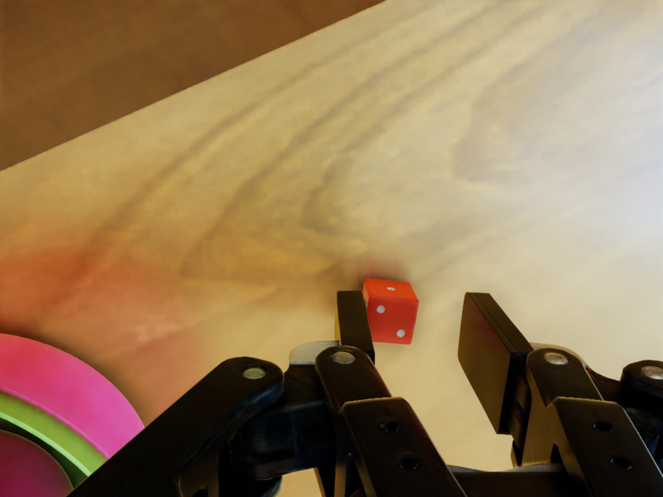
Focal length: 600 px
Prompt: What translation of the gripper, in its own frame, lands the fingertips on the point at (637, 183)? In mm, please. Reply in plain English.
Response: The hand-frame displacement from the fingertips to the point at (637, 183) is 73 millimetres right, 35 millimetres up and 22 millimetres forward.

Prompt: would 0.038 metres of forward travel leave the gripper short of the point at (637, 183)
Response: Nope.

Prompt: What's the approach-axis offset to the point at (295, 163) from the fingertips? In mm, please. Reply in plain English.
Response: The approach-axis offset between the TCP and the point at (295, 163) is 21 millimetres.

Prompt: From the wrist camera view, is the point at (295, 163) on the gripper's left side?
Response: Yep.

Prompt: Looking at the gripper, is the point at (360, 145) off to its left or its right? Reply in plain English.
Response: For alignment with the point at (360, 145), the direction of travel is left.

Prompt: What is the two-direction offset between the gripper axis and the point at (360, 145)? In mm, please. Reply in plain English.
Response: The sideways and vertical offset from the gripper's axis to the point at (360, 145) is 12 millimetres left and 47 millimetres up.

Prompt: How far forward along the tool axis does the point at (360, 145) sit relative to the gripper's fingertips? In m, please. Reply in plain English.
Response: The fingertips would draw level with the point at (360, 145) after a forward move of 0.02 metres.

